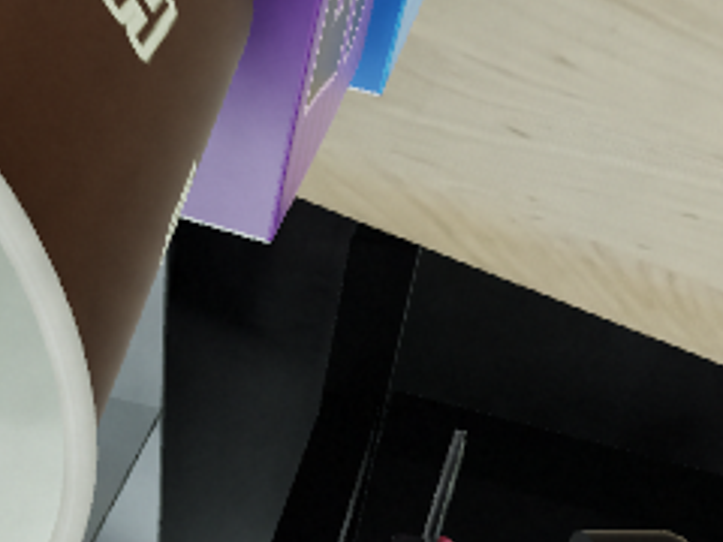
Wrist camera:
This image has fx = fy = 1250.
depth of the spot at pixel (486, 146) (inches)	15
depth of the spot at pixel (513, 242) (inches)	16
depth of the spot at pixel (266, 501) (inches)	66
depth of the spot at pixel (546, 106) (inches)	15
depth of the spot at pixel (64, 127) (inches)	4
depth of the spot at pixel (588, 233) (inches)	16
